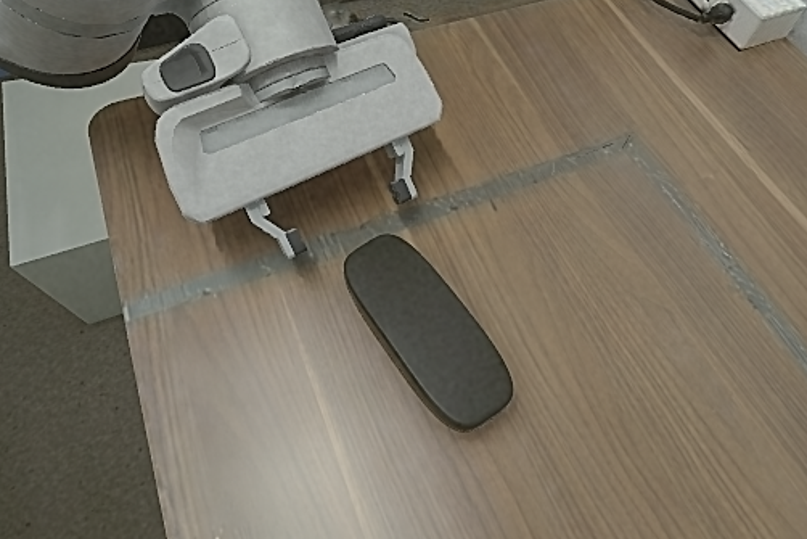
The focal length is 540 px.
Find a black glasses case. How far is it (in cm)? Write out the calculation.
Pixel: (413, 333)
Edges: (364, 243), (490, 419)
Apparent span = √((490 − 364)² + (419 − 243)²) = 216 px
Physical span ≈ 15.9 cm
Distance from the camera = focal length × physical span ÷ apparent span = 540 × 15.9 ÷ 216 = 39.8 cm
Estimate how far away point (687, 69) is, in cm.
58.8
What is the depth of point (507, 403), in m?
0.360
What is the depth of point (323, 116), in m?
0.377
